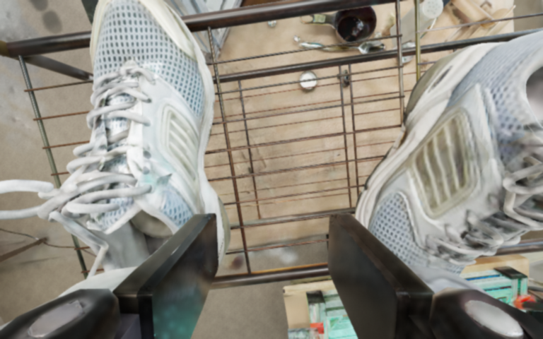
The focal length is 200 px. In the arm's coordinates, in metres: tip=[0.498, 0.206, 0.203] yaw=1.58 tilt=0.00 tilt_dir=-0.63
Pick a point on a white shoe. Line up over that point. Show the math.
White shoe: pixel (6, 215)
Where the gripper would land: (272, 172)
Error right in the image ≈ -0.126 m
Error up in the image ≈ 0.000 m
Image right, in the arm's axes = (cos(yaw), sin(yaw)) = (cos(1.58), sin(1.58)) = (-0.009, 1.000)
Image up, in the arm's axes = (-sin(yaw), cos(yaw)) = (-1.000, -0.009)
Move = error right * image right + error up * image up = -0.126 * (-0.009, 1.000) + 0.000 * (-1.000, -0.009) = (0.001, -0.126) m
New position = tip + move = (0.498, 0.206) + (0.001, -0.126) = (0.499, 0.080) m
Distance to move = sqrt(0.001^2 + (-0.126)^2) = 0.126 m
Lined up to begin with (within 0.02 m)? 0.126 >= 0.02, so no
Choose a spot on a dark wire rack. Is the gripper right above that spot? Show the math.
Dark wire rack: pixel (302, 10)
Where the gripper would land: (272, 172)
Error right in the image ≈ 0.029 m
Error up in the image ≈ 0.161 m
Image right, in the arm's axes = (cos(yaw), sin(yaw)) = (cos(1.58), sin(1.58)) = (-0.009, 1.000)
Image up, in the arm's axes = (-sin(yaw), cos(yaw)) = (-1.000, -0.009)
Move = error right * image right + error up * image up = 0.029 * (-0.009, 1.000) + 0.161 * (-1.000, -0.009) = (-0.161, 0.028) m
New position = tip + move = (0.498, 0.206) + (-0.161, 0.028) = (0.337, 0.234) m
Distance to move = sqrt((-0.161)^2 + 0.028^2) = 0.163 m
Lined up (within 0.02 m)? 0.163 >= 0.02, so no
